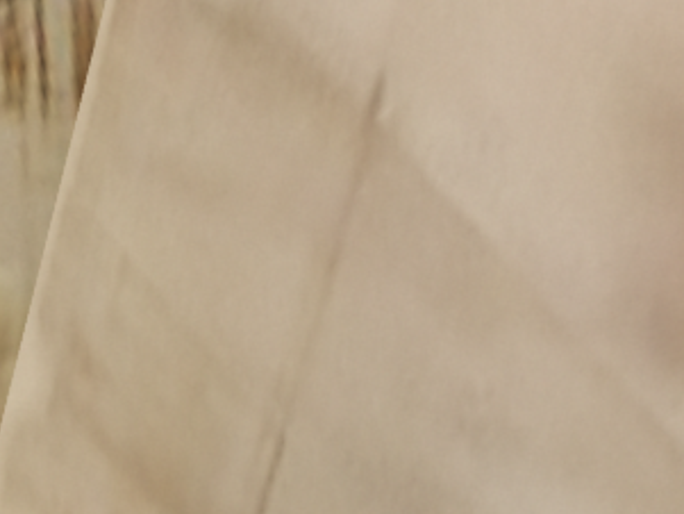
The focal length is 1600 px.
### Identify whichever of the spot at (232, 60) and the spot at (46, 57) lies farther from the camera. Reply in plain English.
The spot at (46, 57) is deeper.

### Identify whichever of the spot at (107, 501) and the spot at (569, 467) lies farther from the camera. Reply in plain English.
The spot at (107, 501) is deeper.

### Camera-to-spot at (255, 42) range? Reply in plain English.
About 278 mm.

### In this picture, how far from the camera is the spot at (326, 376)? Reply in plain English.
About 274 mm.

### please estimate depth for the spot at (205, 360)
Reply in plain English.
297 mm, roughly.

### The spot at (326, 376) and the spot at (46, 57): distance? Reply in plain English.
I get 124 mm.

### Can you measure the spot at (255, 42) to the spot at (205, 360)? Reply in plain English.
About 60 mm.

### If you stretched a string from the spot at (569, 467) straight to the spot at (232, 60), how long would it be? Reply in plain English.
96 mm

